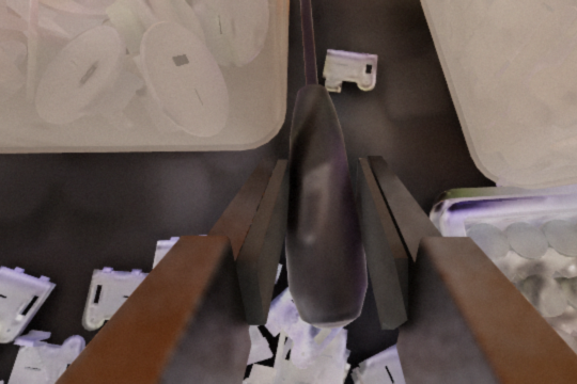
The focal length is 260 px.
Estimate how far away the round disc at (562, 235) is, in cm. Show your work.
Real span ≈ 1.1 cm
Endpoints: (561, 219), (564, 255)
Span in the image = √((564 - 561)² + (255 - 219)²) = 36 px
Depth = focal length × real span / span in the image = 260 × 1.1 / 36 = 7.9 cm
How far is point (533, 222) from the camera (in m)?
0.084
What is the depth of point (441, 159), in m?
0.095
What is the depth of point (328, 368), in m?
0.074
